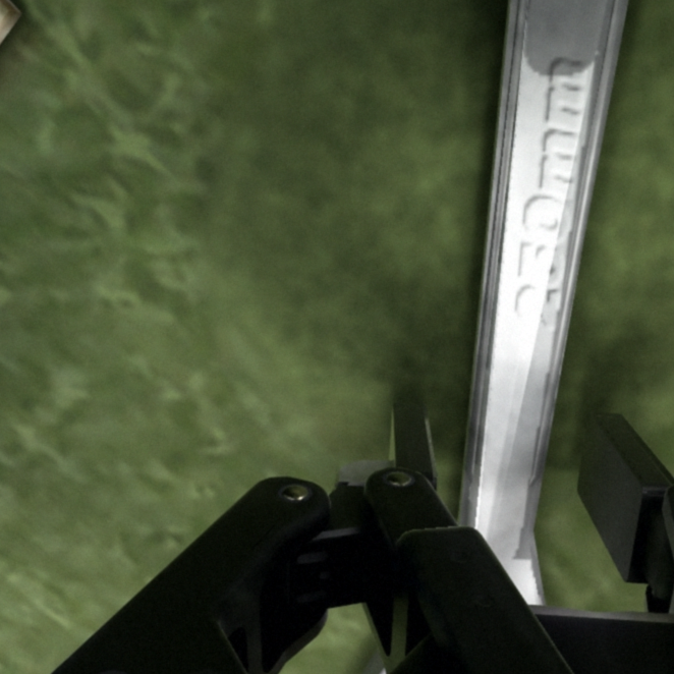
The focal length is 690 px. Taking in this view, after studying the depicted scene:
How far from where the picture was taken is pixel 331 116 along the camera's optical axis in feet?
0.517

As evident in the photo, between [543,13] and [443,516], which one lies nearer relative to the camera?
[443,516]

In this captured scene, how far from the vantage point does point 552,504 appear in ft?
0.603

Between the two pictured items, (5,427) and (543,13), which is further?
(5,427)

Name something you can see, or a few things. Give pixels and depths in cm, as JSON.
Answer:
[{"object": "silver adjustable wrench", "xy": [561, 160], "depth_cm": 14.9}]

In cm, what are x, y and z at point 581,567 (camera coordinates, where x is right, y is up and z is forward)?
(6.8, -6.4, 18.9)

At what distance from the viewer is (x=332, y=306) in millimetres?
171

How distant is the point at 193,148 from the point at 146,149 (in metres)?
0.011

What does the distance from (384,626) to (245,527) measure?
3.2 centimetres

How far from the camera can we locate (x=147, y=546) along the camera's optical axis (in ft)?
0.641

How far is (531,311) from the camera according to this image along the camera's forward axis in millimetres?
158

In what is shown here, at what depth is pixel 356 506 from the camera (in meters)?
0.125

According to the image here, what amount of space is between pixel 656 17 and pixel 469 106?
1.67 inches

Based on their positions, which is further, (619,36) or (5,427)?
(5,427)

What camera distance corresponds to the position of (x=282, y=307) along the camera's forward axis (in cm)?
17.2

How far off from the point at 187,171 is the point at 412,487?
92 mm

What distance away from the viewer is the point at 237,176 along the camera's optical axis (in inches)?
6.41

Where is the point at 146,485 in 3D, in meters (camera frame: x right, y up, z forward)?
(-0.053, -0.041, 0.189)
